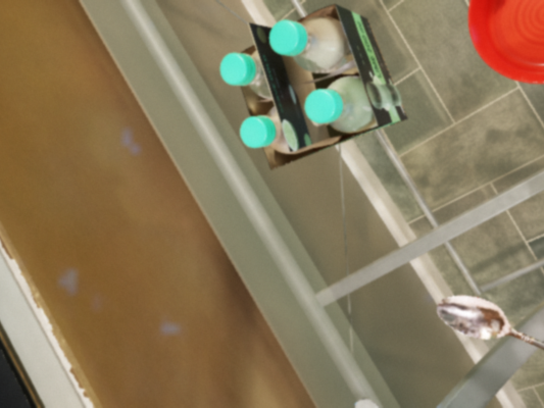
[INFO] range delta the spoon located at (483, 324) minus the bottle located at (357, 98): 10cm
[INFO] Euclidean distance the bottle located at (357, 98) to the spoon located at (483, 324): 27cm
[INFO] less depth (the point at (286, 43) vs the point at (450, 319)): the point at (286, 43)
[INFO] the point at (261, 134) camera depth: 43cm
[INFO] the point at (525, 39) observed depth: 48cm
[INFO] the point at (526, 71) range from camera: 47cm
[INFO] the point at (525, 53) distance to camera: 48cm
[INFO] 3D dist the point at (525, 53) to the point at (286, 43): 23cm
